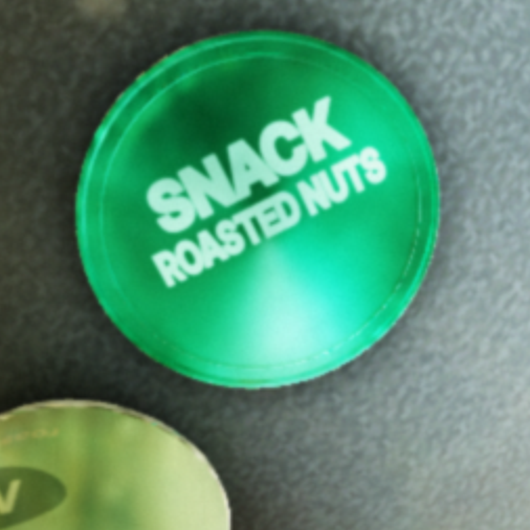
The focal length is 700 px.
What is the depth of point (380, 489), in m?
0.190
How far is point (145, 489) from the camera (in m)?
0.148
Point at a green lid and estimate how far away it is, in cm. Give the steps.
Position in the image: (262, 252)
Edges: (127, 338), (386, 79)
Span in pixels = sqrt((386 - 127)**2 + (338 - 79)**2) = 366 px
True span ~ 8.6 cm
Distance = focal length * true span / span in pixels = 700 * 8.6 / 366 = 16.4 cm
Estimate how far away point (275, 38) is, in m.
0.148
